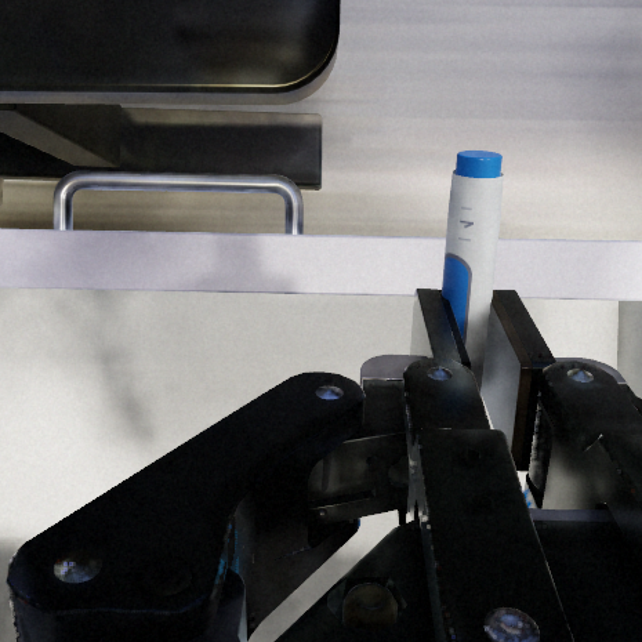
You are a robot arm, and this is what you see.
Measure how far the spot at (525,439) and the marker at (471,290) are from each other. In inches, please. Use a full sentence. The vector from the spot at (525,439) to the marker at (471,290) has a length of 1.3 in.
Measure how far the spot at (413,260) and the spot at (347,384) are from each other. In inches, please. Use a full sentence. The vector from the spot at (413,260) to the spot at (347,384) has a length of 4.9 in.
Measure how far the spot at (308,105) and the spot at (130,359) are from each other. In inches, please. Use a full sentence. The vector from the spot at (308,105) to the spot at (130,359) has a length of 28.0 in.
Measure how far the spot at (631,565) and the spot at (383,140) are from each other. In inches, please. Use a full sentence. The vector from the spot at (631,565) to the spot at (383,140) has a length of 38.3 in.
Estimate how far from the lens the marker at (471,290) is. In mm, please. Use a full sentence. Looking through the camera, the marker at (471,290) is about 154 mm away.
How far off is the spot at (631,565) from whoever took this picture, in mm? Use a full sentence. The camera sees the spot at (631,565) at a depth of 89 mm.
